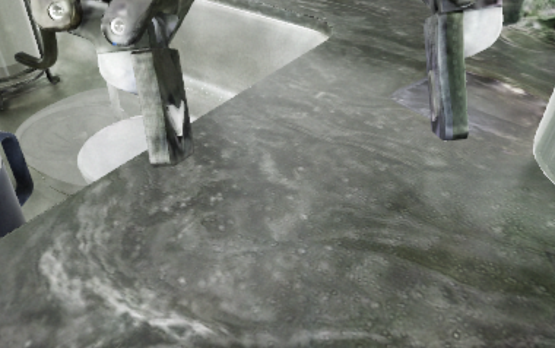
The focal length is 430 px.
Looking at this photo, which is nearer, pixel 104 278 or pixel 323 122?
pixel 104 278

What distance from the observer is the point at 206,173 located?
215mm

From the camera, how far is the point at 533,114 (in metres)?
0.263

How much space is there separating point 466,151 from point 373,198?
2.83 inches

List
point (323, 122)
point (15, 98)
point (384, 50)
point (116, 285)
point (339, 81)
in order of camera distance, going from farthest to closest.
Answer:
point (15, 98)
point (384, 50)
point (339, 81)
point (323, 122)
point (116, 285)

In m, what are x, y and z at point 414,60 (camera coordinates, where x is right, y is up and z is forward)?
(0.109, 0.090, 0.326)

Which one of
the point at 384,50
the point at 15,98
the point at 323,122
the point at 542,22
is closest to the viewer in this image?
the point at 323,122

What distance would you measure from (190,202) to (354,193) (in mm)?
76

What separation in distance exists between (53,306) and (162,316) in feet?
0.124

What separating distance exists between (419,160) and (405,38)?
181 mm

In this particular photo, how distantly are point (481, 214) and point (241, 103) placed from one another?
0.504ft

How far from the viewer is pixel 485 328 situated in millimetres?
149

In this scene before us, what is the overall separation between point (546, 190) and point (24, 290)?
0.231 meters

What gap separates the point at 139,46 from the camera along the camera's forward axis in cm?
13.5

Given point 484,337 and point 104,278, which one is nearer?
point 484,337

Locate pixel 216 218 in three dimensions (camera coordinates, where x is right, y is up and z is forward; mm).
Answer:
(-25, -19, 191)

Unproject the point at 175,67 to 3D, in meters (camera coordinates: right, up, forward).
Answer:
(-0.034, 0.036, 0.148)

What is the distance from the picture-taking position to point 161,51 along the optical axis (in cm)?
13.8

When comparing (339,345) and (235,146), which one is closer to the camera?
(339,345)

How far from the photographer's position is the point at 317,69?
0.309 meters

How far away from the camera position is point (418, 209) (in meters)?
0.195

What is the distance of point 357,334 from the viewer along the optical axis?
0.148 m

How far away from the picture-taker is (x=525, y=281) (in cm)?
16.3
